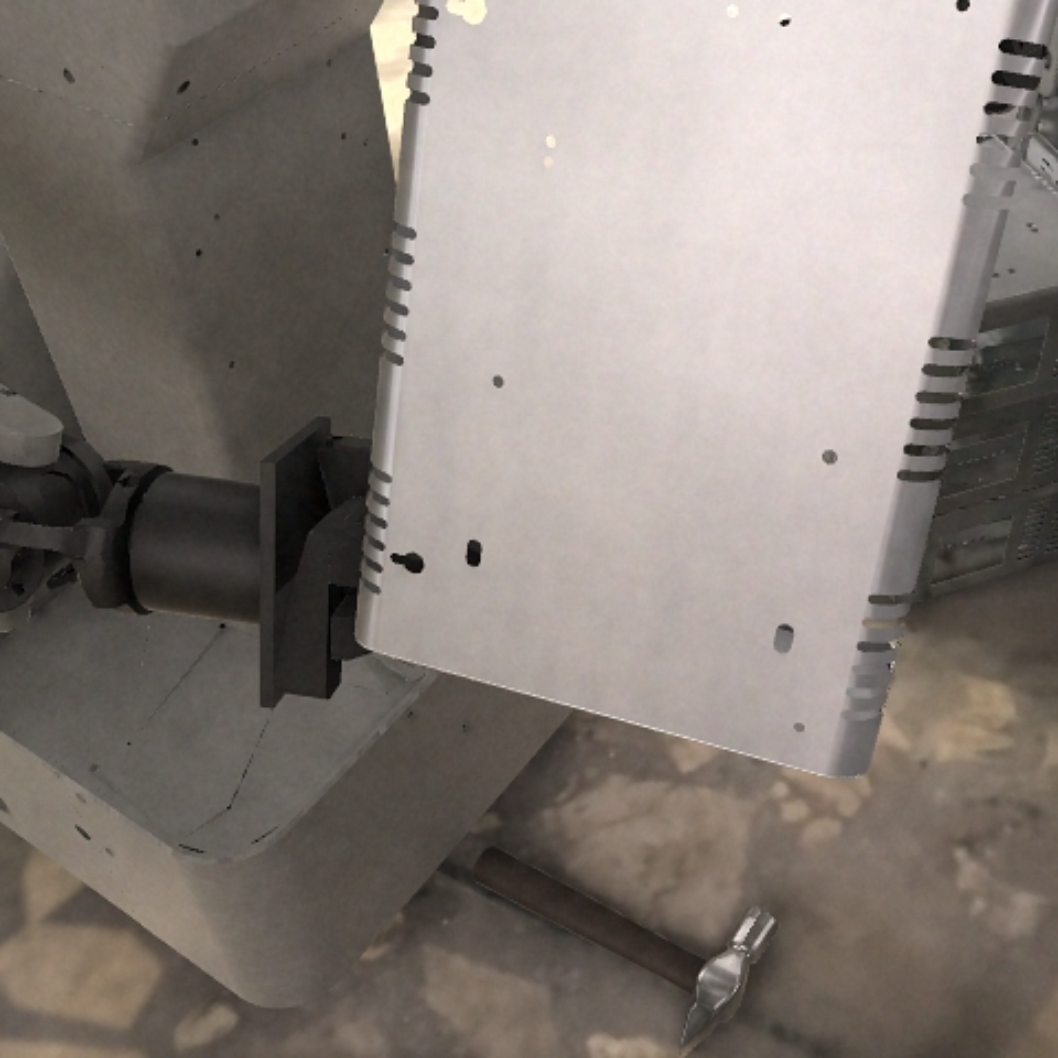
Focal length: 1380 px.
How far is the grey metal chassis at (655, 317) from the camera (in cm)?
45.8
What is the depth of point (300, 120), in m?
0.769
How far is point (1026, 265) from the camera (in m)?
1.067
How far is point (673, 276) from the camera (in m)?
0.415
